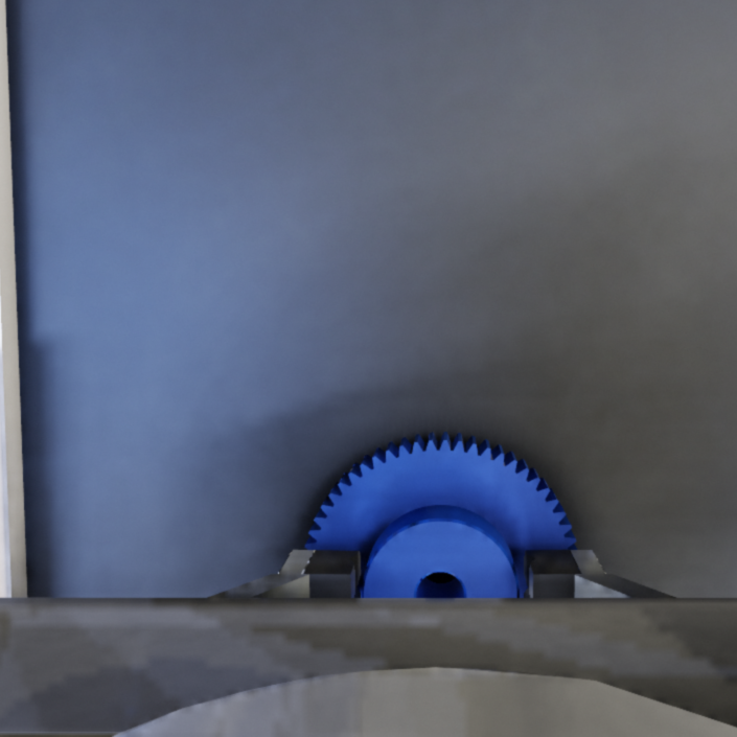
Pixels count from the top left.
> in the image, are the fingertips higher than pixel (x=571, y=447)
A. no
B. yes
A. no
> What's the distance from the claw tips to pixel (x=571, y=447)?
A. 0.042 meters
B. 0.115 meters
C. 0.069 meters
A. 0.042 meters
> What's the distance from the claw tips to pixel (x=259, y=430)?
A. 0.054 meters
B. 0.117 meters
A. 0.054 meters
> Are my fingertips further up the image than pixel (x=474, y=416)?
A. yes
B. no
B. no
